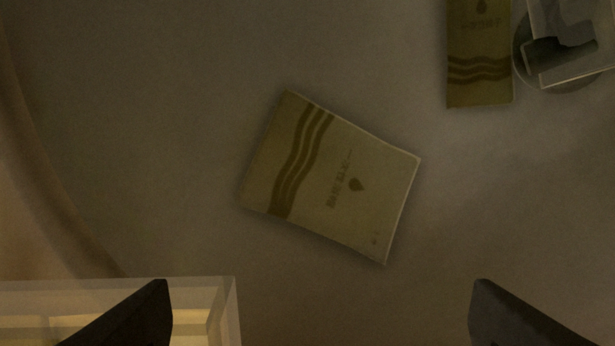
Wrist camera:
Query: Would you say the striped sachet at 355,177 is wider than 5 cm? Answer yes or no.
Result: yes
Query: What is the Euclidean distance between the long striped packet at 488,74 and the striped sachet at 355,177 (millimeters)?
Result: approx. 111 mm
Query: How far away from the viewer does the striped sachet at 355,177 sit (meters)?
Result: approx. 0.30 m
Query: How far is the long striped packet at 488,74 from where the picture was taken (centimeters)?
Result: approx. 32 cm
